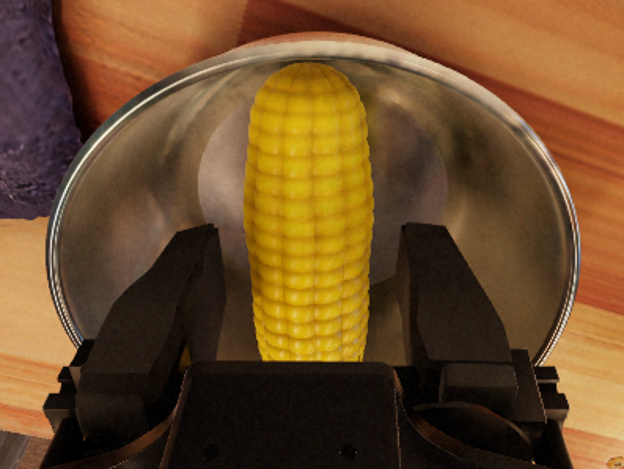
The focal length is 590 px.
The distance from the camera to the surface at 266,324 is 5.8 in.
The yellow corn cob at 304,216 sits 5.1 in from the camera.
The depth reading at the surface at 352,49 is 3.8 in.
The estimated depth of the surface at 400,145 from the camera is 6.2 in.
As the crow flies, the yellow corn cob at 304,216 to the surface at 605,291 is 4.5 in.
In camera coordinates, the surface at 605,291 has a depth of 7.3 in.
